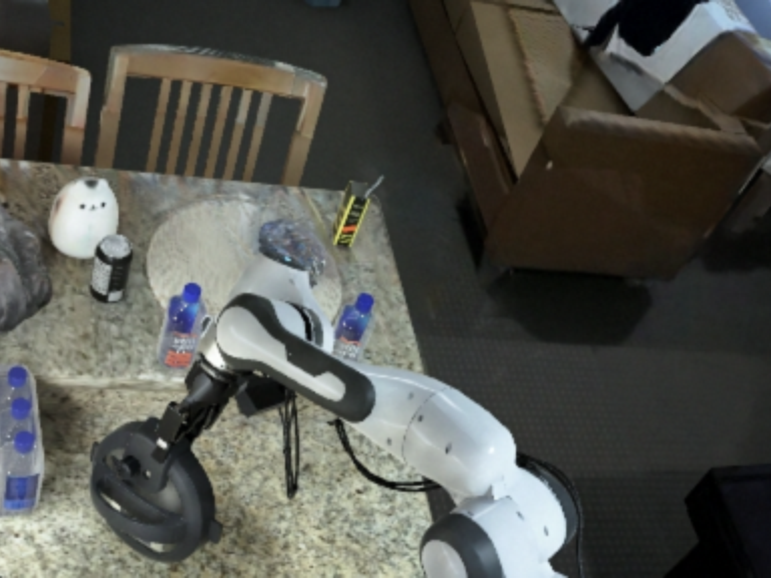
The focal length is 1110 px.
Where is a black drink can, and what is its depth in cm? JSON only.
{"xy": [105, 267], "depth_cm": 189.2}
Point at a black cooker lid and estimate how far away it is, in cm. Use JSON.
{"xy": [171, 506], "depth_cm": 164.6}
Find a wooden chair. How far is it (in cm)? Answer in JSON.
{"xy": [223, 69], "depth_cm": 239.8}
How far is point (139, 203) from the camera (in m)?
2.156
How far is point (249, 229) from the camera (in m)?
2.184
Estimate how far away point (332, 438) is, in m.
2.050
